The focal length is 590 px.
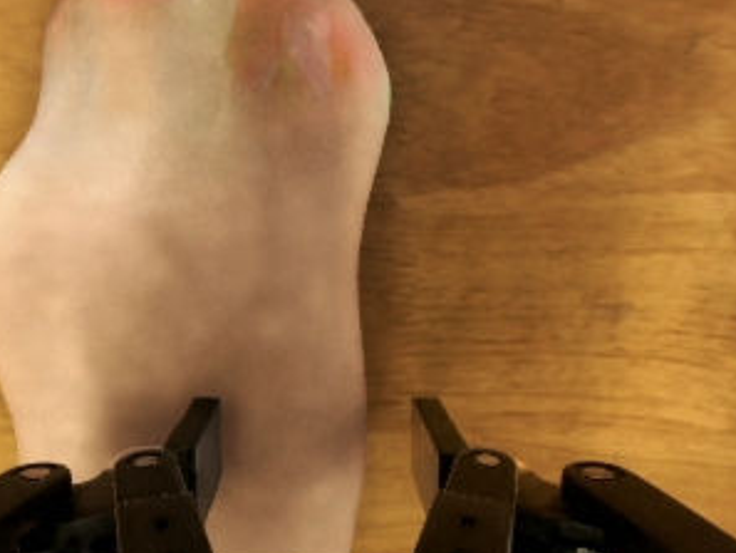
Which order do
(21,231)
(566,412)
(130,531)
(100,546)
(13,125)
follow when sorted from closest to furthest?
(130,531) → (100,546) → (21,231) → (13,125) → (566,412)

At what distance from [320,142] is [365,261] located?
0.175ft

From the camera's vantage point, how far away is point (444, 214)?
0.183 meters

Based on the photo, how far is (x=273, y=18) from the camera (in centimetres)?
12.9

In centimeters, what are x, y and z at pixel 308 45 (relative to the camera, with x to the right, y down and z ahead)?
(-1.4, -5.2, 13.1)

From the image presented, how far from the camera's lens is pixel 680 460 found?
0.200 m

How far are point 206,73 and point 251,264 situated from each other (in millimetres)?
46

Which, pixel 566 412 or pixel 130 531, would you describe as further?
pixel 566 412

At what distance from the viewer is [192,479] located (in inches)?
4.81

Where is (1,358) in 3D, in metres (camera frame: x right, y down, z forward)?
(-0.096, 0.021, 0.147)

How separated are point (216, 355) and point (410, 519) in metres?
0.093

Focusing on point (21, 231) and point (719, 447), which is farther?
point (719, 447)

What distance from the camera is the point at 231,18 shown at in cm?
12.9

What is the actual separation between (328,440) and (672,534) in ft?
0.280

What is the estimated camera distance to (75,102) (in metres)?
0.145

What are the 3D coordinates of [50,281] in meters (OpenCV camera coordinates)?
(-0.079, 0.001, 0.140)

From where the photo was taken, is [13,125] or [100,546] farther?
[13,125]

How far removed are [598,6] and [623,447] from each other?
5.41 inches

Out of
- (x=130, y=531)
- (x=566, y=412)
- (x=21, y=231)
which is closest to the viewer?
(x=130, y=531)

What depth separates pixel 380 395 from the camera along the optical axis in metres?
0.190

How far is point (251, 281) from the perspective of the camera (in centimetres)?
14.5

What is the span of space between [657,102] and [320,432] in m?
0.139

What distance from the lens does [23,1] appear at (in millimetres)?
164
